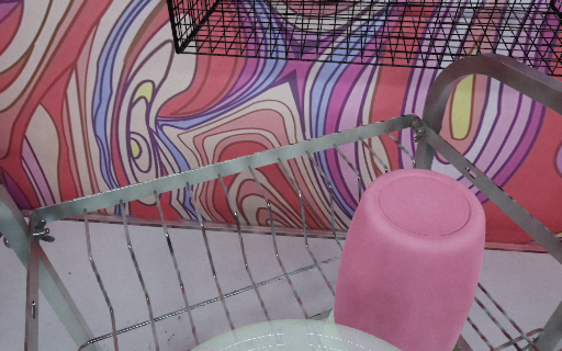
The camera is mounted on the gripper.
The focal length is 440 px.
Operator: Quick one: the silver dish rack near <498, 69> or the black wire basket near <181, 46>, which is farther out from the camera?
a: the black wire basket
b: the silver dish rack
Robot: a
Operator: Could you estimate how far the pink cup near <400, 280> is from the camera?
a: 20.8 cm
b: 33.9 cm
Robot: a
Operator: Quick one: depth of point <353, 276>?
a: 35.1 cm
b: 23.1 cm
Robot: b
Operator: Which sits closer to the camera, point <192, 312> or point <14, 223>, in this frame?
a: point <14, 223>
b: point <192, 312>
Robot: a
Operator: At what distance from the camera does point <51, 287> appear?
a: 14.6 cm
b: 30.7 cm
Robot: b
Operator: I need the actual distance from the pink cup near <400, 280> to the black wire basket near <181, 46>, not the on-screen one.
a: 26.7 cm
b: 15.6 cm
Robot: a
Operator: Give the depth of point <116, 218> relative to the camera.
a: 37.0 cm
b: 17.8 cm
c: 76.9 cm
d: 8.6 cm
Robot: c
